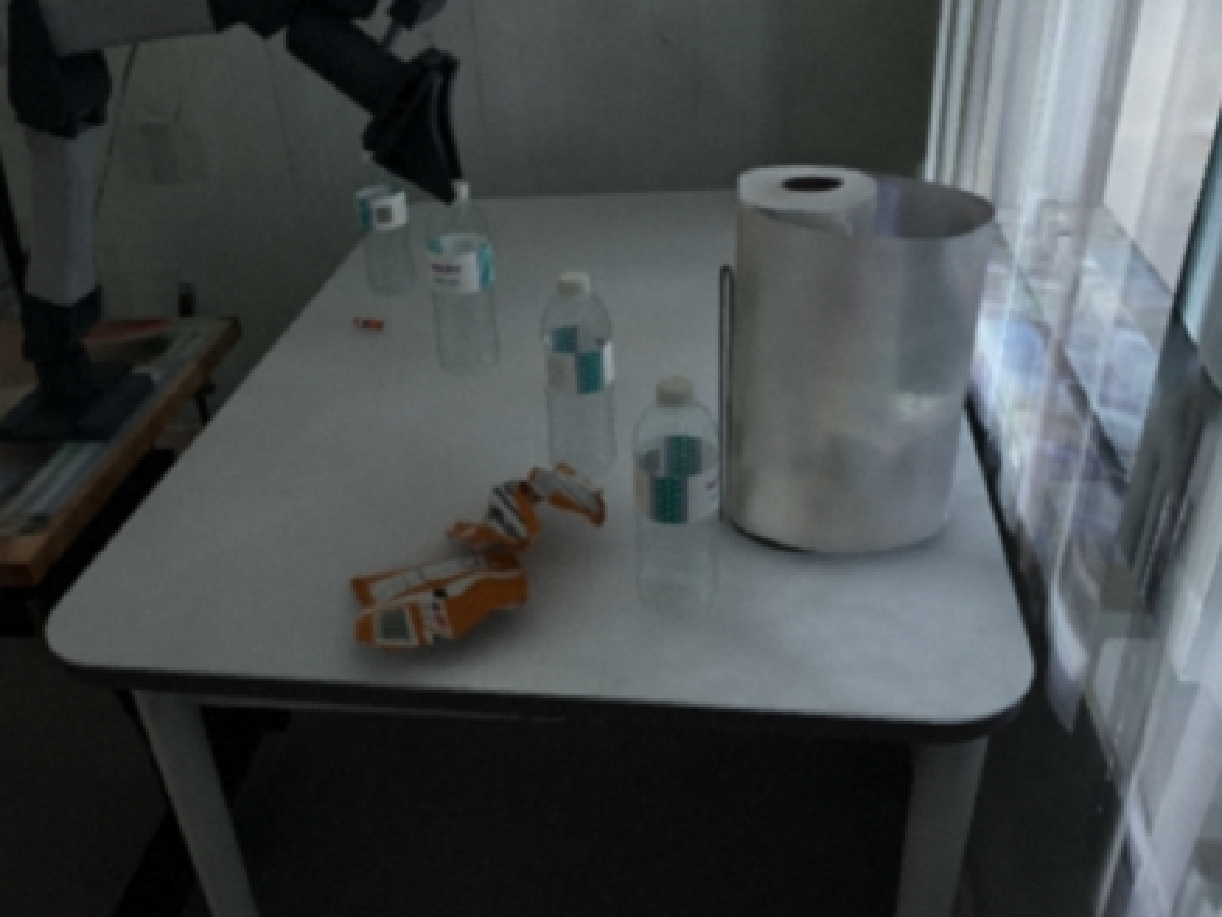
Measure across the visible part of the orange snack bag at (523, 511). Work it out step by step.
Physical span ≈ 13.3 cm
Edge pixels: (451, 538), (596, 486)
Apparent span = √((596 − 451)² + (538 − 486)²) = 154 px
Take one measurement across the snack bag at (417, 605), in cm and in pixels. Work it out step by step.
Physical span ≈ 13.8 cm
Edge pixels: (356, 617), (526, 585)
Apparent span = √((526 − 356)² + (617 − 585)²) = 173 px
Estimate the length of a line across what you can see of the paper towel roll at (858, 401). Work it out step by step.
Physical span ≈ 29.9 cm
Edge pixels: (853, 551), (867, 171)
Apparent span = √((867 − 853)² + (551 − 171)²) = 380 px
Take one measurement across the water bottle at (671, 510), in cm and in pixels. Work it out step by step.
Physical span ≈ 6.2 cm
Edge pixels: (633, 510), (716, 510)
Apparent span = 716 − 633 = 83 px
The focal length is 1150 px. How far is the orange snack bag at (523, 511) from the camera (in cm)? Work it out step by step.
Depth = focal length × physical span ÷ apparent span = 1150 × 13.3 ÷ 154 = 99.3 cm
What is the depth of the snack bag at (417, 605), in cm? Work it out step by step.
Depth = focal length × physical span ÷ apparent span = 1150 × 13.8 ÷ 173 = 91.7 cm
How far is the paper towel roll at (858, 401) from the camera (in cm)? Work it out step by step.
Depth = focal length × physical span ÷ apparent span = 1150 × 29.9 ÷ 380 = 90.5 cm
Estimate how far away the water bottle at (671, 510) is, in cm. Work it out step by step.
Depth = focal length × physical span ÷ apparent span = 1150 × 6.2 ÷ 83 = 85.9 cm
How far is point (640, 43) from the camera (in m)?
2.036
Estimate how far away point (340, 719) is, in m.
2.028
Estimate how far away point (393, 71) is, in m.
1.052
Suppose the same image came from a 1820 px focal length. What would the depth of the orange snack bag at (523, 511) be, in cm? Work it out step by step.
Depth = focal length × physical span ÷ apparent span = 1820 × 13.3 ÷ 154 = 157.2 cm
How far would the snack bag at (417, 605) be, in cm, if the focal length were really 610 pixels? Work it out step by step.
Depth = focal length × physical span ÷ apparent span = 610 × 13.8 ÷ 173 = 48.7 cm
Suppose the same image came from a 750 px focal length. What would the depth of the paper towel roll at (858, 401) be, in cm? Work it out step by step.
Depth = focal length × physical span ÷ apparent span = 750 × 29.9 ÷ 380 = 59.0 cm
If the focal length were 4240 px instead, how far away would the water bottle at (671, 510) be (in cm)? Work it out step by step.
Depth = focal length × physical span ÷ apparent span = 4240 × 6.2 ÷ 83 = 316.7 cm
